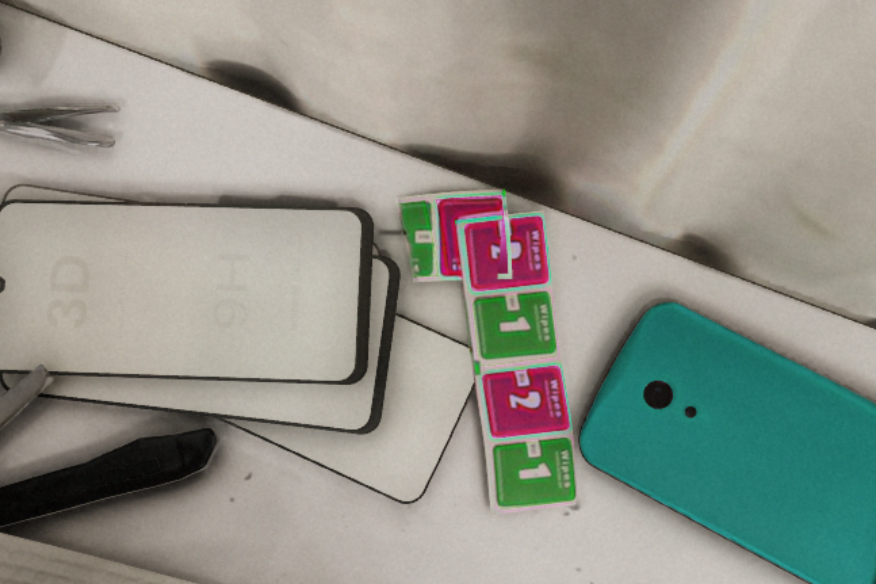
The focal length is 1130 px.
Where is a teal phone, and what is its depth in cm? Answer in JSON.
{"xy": [672, 441], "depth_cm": 42.7}
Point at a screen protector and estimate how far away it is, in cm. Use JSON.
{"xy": [339, 407], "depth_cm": 43.9}
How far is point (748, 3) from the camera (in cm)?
27.7
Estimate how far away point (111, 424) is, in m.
0.449
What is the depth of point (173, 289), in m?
0.446
